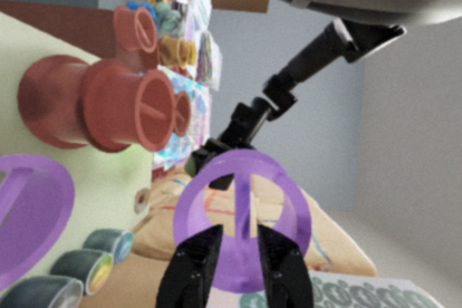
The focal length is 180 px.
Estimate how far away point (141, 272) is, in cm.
37.3
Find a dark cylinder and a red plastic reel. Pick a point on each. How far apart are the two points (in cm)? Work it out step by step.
Dark cylinder: pixel (88, 272), depth ≈ 27.6 cm
Red plastic reel: pixel (40, 86), depth ≈ 23.2 cm
Offset across the image ≈ 27.2 cm
Depth offset = 27.6 − 23.2 = 4.4 cm
Total distance = √(offset across the image² + depth offset²) = √(27.2² + 4.4²) = 27.6 cm
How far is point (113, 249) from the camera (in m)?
0.331
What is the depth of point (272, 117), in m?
0.665
